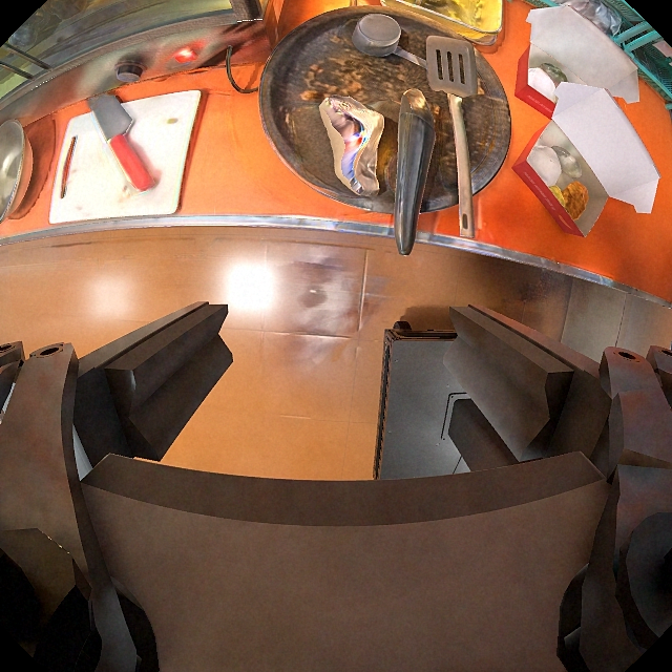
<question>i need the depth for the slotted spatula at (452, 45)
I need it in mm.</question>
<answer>274 millimeters</answer>
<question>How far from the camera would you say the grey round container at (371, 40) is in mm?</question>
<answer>270 millimeters</answer>
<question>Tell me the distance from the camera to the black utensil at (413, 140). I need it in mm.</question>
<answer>279 millimeters</answer>
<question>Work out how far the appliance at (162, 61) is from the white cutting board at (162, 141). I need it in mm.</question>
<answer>136 millimeters</answer>
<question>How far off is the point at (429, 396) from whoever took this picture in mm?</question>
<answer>900 millimeters</answer>
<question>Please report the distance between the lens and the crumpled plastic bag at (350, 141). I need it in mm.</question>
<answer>277 millimeters</answer>
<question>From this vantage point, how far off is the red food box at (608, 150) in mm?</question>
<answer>274 millimeters</answer>
